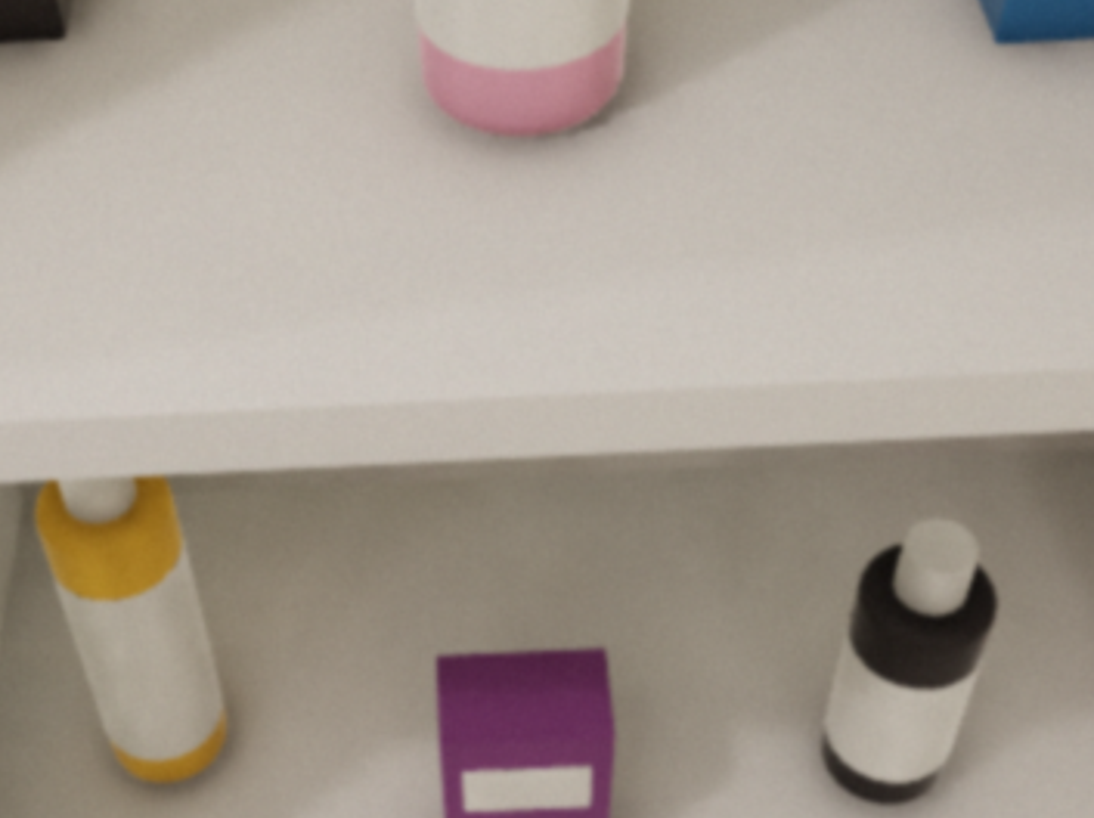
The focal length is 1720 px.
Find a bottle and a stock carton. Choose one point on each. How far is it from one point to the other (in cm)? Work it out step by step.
Bottle: pixel (147, 673), depth ≈ 66.6 cm
Stock carton: pixel (512, 708), depth ≈ 63.2 cm
Difference in the image plane ≈ 14.0 cm
Depth difference = 66.6 - 63.2 = 3.4 cm
Distance = sqrt(difference in the image plane^2 + depth difference^2) = sqrt(14.0^2 + 3.4^2) = 14.4 cm
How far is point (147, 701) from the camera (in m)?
0.680
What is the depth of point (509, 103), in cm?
40.4
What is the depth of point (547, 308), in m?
0.376
